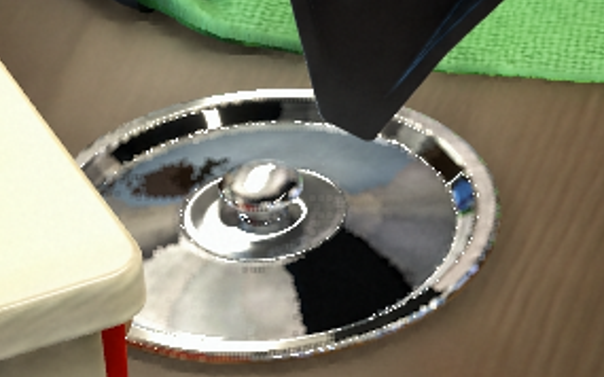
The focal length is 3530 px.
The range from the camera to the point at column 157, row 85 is 0.783m.
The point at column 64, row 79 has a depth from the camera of 0.788m.
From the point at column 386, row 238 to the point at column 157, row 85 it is 0.085m.
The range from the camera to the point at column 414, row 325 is 0.702m.
